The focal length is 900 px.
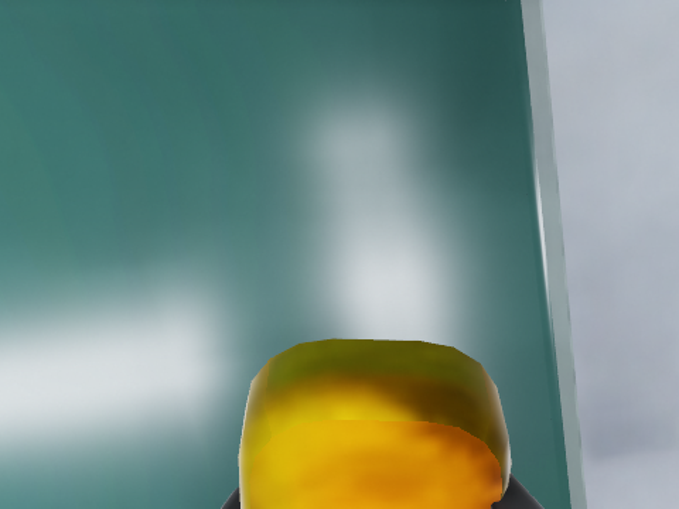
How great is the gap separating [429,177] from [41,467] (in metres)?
0.091

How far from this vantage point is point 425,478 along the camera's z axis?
0.297ft

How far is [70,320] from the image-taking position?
0.498 feet

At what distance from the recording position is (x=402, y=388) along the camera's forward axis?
0.091 metres

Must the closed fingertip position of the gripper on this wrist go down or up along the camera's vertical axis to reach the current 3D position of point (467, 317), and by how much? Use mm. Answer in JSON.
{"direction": "up", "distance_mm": 21}

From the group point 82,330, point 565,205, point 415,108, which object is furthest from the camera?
point 565,205

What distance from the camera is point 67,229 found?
0.470ft

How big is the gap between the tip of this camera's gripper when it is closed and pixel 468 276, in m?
0.047

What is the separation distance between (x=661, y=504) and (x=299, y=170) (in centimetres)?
123.0

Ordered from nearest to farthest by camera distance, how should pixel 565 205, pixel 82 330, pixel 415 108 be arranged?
pixel 415 108
pixel 82 330
pixel 565 205

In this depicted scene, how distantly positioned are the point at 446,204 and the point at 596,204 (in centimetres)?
92.1

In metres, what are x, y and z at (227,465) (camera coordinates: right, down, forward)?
(-0.021, 0.039, 0.166)

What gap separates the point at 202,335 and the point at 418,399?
69mm

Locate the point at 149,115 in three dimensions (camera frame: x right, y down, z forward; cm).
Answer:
(-2.8, -2.1, 13.4)

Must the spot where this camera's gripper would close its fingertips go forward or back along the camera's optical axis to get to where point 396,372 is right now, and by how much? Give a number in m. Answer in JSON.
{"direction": "back", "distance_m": 0.018}

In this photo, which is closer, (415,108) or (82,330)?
(415,108)

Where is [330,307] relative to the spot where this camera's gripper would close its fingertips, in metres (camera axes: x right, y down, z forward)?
(-0.005, -0.023, 0.037)

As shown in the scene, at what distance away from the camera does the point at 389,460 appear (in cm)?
9.0

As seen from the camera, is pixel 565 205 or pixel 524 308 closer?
pixel 524 308

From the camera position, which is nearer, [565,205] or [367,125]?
[367,125]

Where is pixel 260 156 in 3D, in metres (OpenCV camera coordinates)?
(-0.012, -0.015, 0.136)

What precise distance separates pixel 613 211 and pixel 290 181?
0.938 m

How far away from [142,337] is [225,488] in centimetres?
3.6

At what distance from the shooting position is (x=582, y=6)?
35.93 inches

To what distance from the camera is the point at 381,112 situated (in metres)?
0.132

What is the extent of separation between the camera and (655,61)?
0.938 m

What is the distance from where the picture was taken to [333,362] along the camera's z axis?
0.095m
